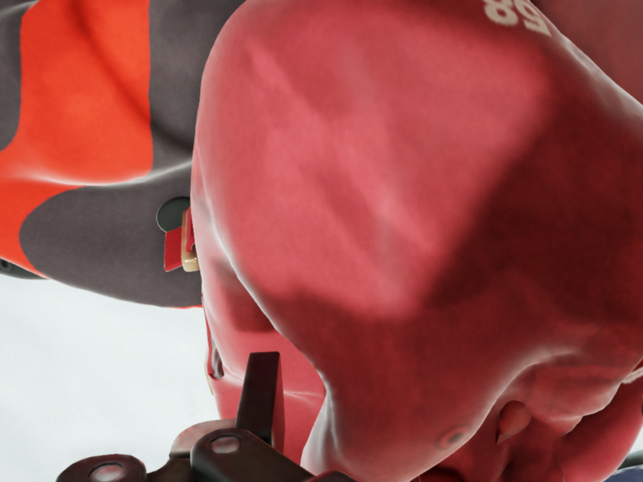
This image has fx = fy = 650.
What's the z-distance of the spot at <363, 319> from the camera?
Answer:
Maybe 12.2 cm.
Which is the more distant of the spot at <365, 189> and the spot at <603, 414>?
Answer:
The spot at <603, 414>, I'd say.
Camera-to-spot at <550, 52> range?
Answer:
The spot at <550, 52> sits about 11.7 cm away.
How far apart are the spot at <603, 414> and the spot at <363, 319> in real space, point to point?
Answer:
It comes to 8.8 cm.
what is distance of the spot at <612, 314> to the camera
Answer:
That's 12.2 cm.
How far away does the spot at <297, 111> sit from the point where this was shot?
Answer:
I'd estimate 11.9 cm.
